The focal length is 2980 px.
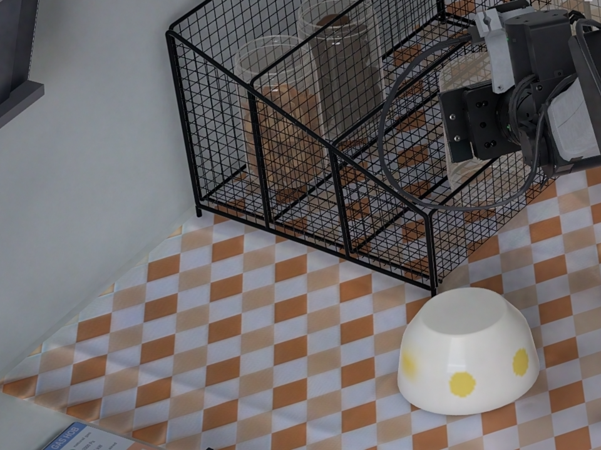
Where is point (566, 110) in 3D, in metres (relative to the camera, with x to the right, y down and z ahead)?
(0.221, -0.095, 2.474)

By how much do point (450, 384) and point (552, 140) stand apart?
245 millimetres

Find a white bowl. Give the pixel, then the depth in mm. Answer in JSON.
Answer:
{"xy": [495, 350], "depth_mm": 2603}

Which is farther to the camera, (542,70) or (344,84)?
(344,84)

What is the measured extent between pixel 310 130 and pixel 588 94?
484 millimetres

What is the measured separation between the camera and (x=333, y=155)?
2749 mm

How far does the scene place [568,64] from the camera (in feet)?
8.427

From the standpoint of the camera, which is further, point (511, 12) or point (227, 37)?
point (227, 37)

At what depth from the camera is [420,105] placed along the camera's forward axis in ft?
9.901

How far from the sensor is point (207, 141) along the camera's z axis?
2.856 metres

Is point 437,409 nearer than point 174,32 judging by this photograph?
Yes

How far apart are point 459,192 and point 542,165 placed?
0.213m

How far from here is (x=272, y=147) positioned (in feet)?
9.178

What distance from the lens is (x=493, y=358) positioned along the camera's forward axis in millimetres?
2601

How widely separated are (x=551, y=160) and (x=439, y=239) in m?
0.316

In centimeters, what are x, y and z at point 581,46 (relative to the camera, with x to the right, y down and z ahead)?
(21.3, -13.5, 225.0)

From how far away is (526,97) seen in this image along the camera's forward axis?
2639 mm

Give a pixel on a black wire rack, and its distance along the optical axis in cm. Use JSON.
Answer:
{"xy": [431, 258], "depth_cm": 273.6}

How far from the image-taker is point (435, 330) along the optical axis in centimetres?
260.7
